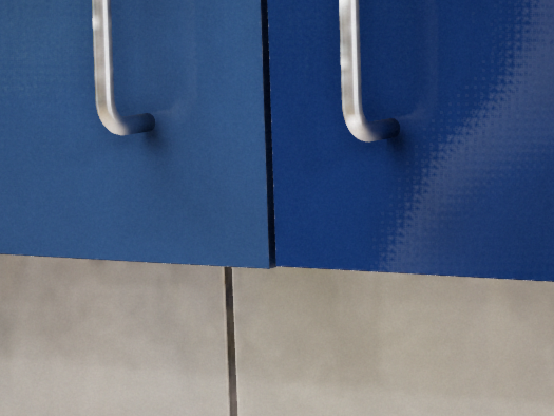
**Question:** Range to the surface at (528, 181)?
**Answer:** In camera coordinates, the surface at (528, 181) has a depth of 95.9cm.

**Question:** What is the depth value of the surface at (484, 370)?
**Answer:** The image puts the surface at (484, 370) at a depth of 141.5cm.

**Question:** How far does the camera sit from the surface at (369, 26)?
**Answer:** From the viewpoint of this photo, the surface at (369, 26) is 98.8cm away.

